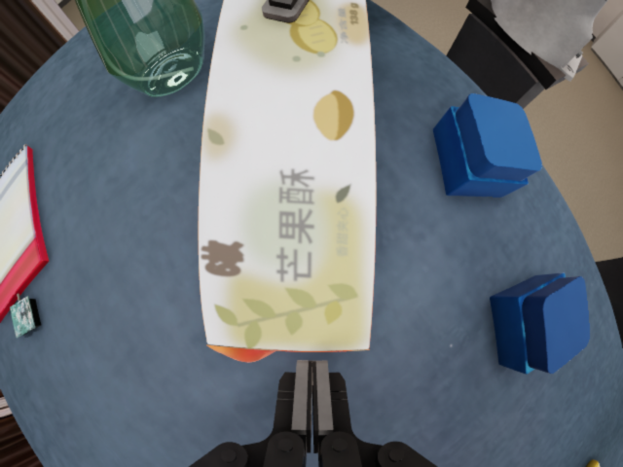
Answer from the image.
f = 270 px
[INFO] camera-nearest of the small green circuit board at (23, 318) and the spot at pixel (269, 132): The spot at pixel (269, 132).
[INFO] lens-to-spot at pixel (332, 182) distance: 13.1 centimeters.
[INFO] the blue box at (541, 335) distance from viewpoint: 13.1 centimeters.
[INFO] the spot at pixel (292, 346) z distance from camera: 13.4 centimeters.
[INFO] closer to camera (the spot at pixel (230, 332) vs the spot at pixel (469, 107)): The spot at pixel (230, 332).
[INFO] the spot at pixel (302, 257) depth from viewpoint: 13.2 centimeters.
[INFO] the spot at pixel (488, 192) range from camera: 19.3 centimeters.
